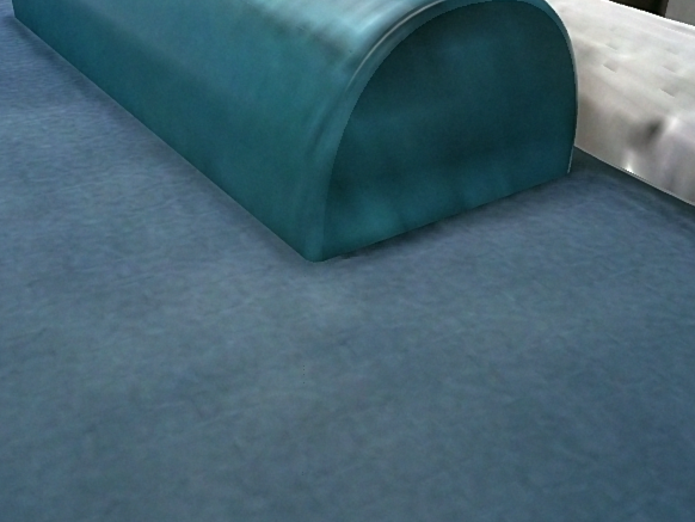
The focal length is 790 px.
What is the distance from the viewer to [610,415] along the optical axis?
0.338 ft

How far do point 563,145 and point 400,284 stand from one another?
5.3cm

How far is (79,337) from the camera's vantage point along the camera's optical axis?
11.4 cm

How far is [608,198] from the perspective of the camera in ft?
0.504

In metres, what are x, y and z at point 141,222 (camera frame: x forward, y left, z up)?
(0.142, 0.037, 0.007)

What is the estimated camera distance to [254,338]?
115 millimetres

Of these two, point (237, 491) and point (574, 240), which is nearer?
point (237, 491)

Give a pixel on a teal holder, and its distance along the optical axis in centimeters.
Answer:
(219, 57), 14.6 centimeters

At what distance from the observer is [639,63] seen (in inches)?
5.88

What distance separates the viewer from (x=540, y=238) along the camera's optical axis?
0.461ft

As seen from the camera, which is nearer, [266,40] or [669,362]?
[669,362]

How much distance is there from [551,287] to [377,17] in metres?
0.051

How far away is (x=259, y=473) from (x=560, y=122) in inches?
3.71

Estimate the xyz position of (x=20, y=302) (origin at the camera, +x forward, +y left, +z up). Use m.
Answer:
(0.121, 0.050, -0.006)

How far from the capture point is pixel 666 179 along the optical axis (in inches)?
5.70

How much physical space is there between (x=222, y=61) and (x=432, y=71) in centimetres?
4.1

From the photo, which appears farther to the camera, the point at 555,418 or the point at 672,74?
the point at 672,74

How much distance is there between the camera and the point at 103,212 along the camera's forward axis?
14.5 centimetres
